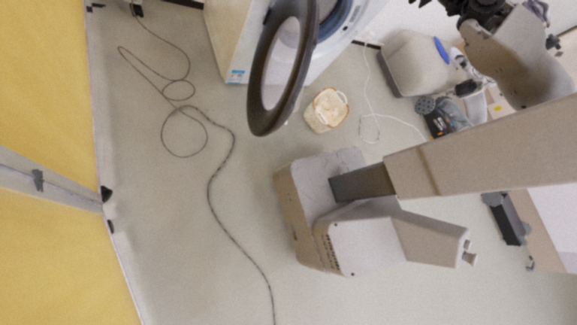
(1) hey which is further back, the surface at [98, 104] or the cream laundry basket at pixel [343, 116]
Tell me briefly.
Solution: The cream laundry basket at pixel [343, 116].
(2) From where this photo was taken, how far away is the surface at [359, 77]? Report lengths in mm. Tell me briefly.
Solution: Close to 1767 millimetres.
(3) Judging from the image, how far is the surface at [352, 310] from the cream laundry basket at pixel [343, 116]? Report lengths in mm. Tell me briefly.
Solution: Around 1153 millimetres, point to point.
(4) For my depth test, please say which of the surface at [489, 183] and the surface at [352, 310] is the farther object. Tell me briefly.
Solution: The surface at [352, 310] is deeper.
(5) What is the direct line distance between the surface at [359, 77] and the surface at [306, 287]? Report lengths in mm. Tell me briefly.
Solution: Best guess: 1716 millimetres.
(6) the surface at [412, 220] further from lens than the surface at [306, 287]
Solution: no
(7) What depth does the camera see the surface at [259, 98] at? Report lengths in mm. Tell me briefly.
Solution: It's 757 millimetres away.
